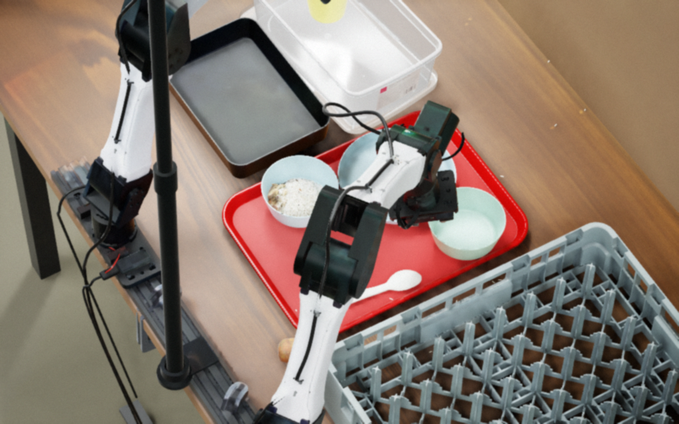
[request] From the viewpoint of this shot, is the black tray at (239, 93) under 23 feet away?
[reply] yes
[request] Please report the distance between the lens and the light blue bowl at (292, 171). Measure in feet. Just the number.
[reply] 10.3
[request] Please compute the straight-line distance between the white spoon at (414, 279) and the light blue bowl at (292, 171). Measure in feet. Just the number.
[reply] 0.9
